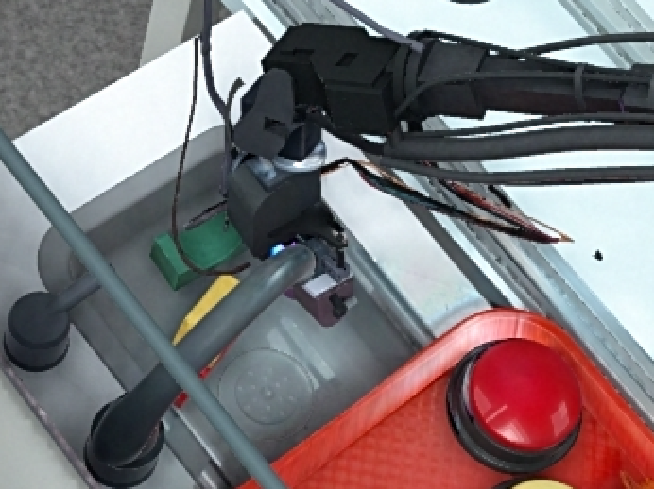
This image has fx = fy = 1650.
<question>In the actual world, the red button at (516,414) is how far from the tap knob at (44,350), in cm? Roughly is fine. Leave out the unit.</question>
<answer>28</answer>
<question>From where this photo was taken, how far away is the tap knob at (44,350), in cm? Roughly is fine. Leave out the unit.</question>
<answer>96</answer>
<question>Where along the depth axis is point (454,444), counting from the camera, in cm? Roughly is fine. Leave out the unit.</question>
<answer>102</answer>
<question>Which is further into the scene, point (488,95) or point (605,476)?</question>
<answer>point (605,476)</answer>
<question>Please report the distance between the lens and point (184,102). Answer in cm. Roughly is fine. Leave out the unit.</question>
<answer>108</answer>
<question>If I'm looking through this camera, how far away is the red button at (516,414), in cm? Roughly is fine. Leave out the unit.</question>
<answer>99</answer>
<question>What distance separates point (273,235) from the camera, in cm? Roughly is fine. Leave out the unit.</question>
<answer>97</answer>
